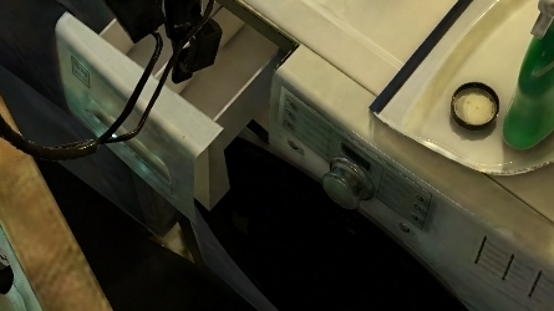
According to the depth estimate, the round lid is 1.6 m from the camera.
